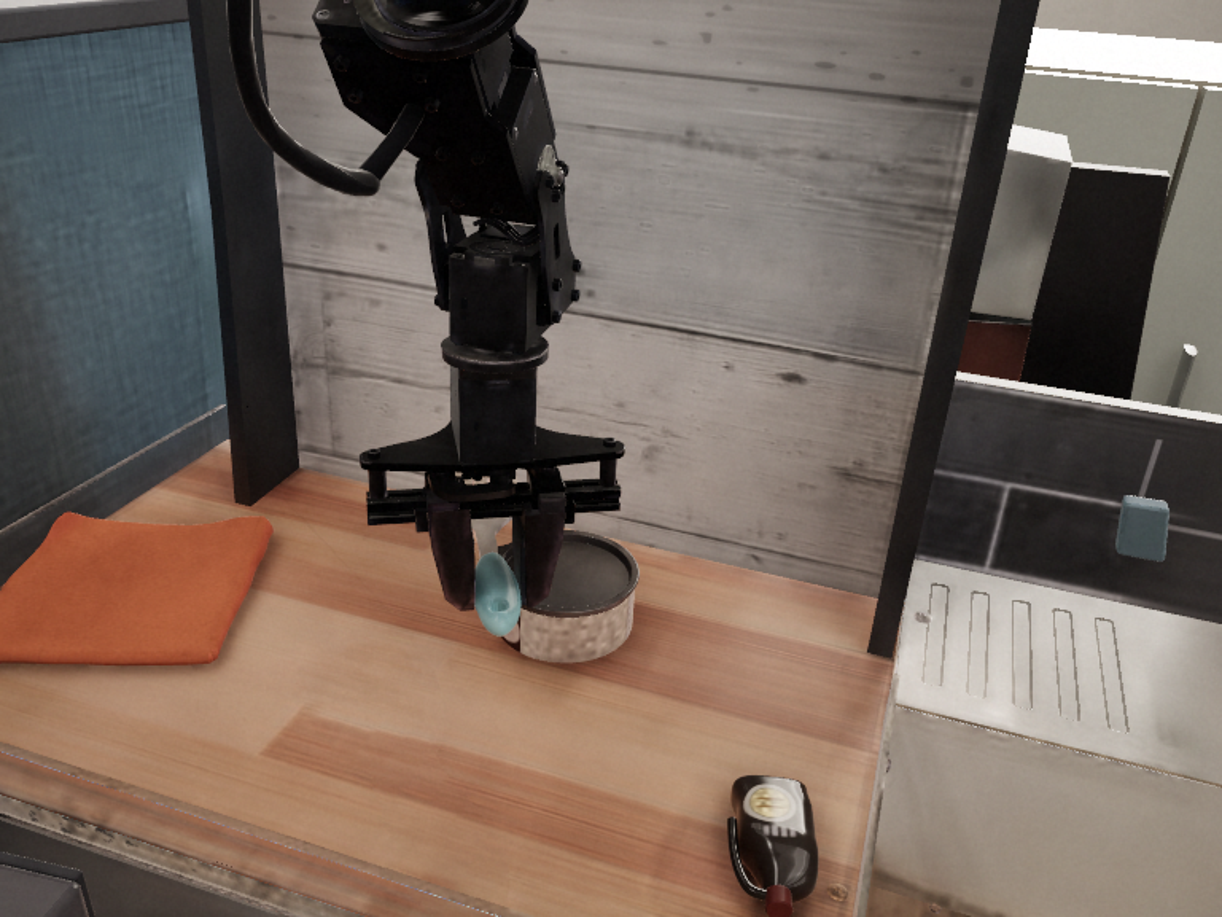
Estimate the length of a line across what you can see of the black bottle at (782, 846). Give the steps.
Physical size ≈ 3.0 cm
Edge pixels: (728, 846), (817, 846)
Size in the image = 817 - 728 = 89 px
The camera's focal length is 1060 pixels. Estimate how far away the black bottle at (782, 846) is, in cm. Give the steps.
Distance from the camera = focal length × physical size / size in the image = 1060 × 3.0 / 89 = 35.7 cm
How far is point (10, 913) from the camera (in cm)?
9.7
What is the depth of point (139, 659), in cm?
44.7
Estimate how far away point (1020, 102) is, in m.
0.92
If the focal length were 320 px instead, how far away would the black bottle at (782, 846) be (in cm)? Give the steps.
Distance from the camera = focal length × physical size / size in the image = 320 × 3.0 / 89 = 10.8 cm
